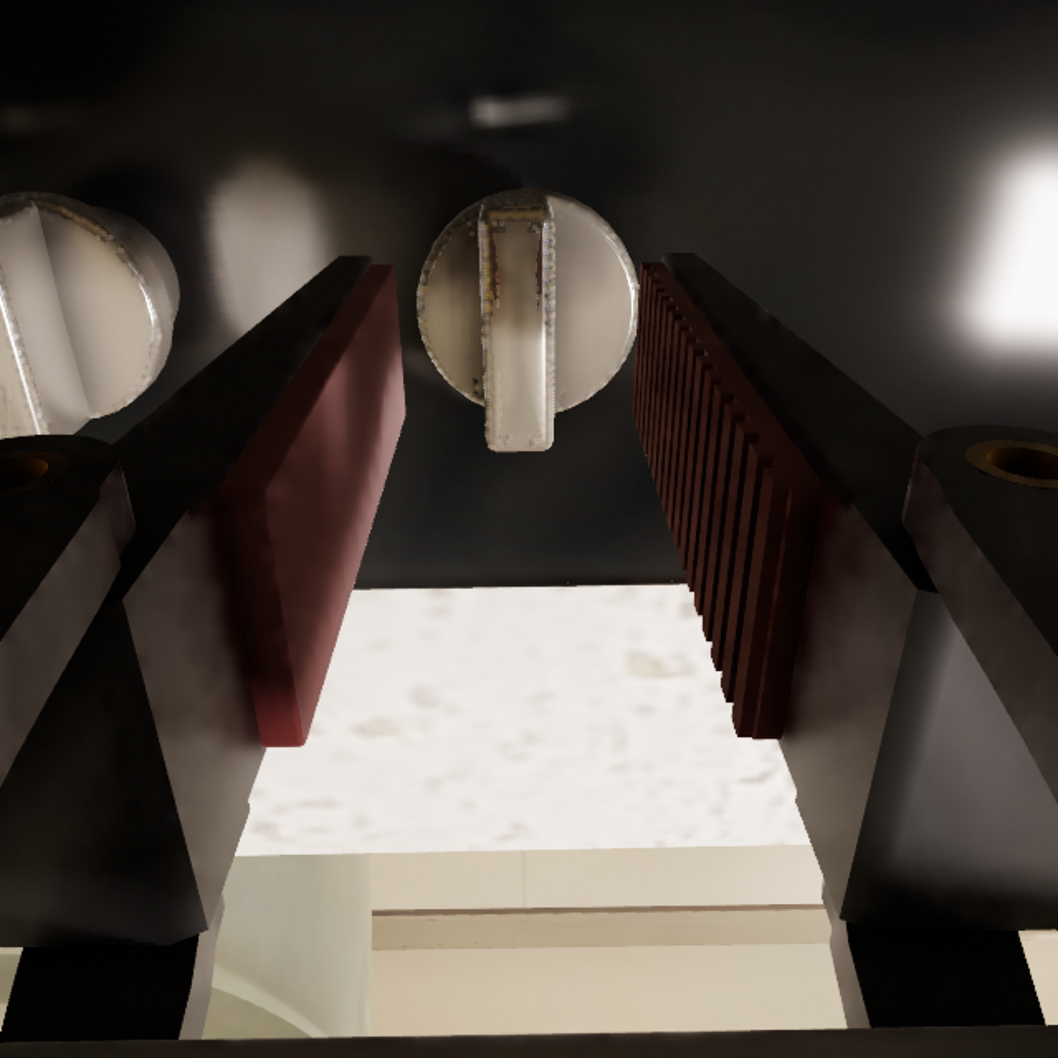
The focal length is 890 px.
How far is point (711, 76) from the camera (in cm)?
16.8
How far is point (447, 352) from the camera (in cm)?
16.4
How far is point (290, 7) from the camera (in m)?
0.162
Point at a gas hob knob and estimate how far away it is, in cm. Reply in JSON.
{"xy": [538, 339], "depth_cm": 14.6}
